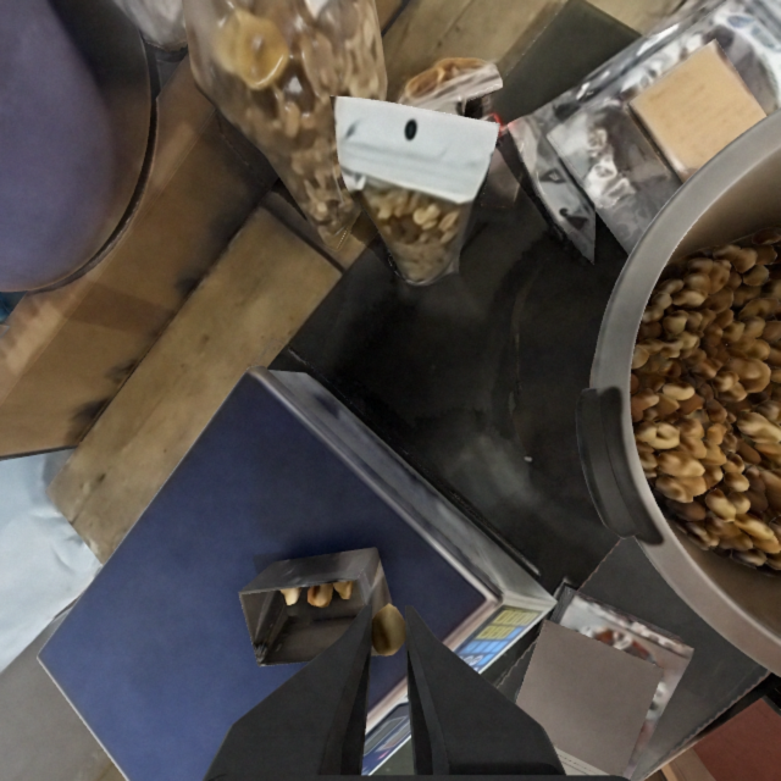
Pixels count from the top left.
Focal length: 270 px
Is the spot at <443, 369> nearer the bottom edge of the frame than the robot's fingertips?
No.
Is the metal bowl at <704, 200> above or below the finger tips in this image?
The metal bowl at <704, 200> appears above the finger tips in the image.
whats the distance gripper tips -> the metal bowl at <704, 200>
The distance separating the metal bowl from the fingertips is 242 millimetres.
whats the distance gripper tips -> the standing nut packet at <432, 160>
The distance separating the standing nut packet at <432, 160> from the fingertips is 245 millimetres.
